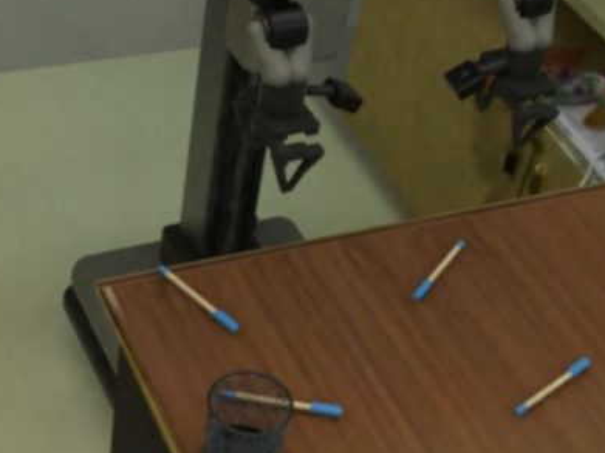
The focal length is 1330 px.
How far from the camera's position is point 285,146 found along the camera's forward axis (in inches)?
64.07

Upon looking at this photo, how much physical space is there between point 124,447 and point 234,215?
2.166 feet

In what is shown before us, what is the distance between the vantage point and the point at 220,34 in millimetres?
2108

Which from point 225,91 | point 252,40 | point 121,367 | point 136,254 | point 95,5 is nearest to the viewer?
point 252,40

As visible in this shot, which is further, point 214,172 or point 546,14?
point 214,172

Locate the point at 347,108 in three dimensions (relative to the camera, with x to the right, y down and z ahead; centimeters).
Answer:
(5.6, -14.9, 168.5)

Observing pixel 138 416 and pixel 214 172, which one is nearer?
pixel 138 416

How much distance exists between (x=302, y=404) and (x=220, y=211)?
2.699 feet

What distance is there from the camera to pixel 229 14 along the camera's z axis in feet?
6.489

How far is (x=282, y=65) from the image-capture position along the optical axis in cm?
160.1

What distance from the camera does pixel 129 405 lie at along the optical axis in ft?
5.590

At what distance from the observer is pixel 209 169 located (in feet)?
7.406

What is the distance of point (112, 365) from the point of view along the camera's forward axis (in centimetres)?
235.0

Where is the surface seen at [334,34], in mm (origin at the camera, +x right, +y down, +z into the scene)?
(48, -288, 1998)

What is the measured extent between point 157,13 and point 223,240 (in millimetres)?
1098

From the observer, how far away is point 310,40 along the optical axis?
1.621 m

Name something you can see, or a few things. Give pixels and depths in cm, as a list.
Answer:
- blue capped pen (231, 326): 160.8 cm

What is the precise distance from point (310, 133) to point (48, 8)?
168.6 centimetres
